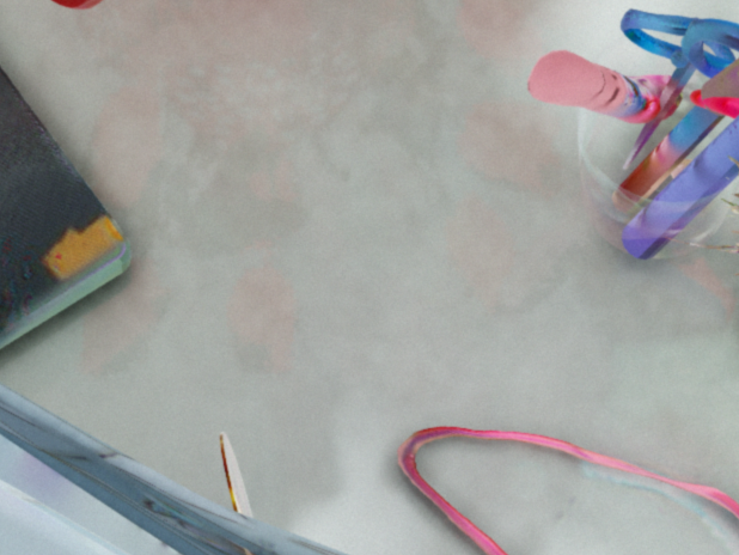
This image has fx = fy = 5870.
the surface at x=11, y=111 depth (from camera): 2.43 metres.
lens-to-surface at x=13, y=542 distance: 2.14 metres.
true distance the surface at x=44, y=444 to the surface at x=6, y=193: 0.19 metres.
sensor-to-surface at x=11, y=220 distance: 2.41 metres.
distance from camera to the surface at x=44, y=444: 2.26 metres.
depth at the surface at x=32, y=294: 2.40 metres.
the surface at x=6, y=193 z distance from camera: 2.41 metres.
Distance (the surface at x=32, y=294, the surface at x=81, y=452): 0.21 metres.
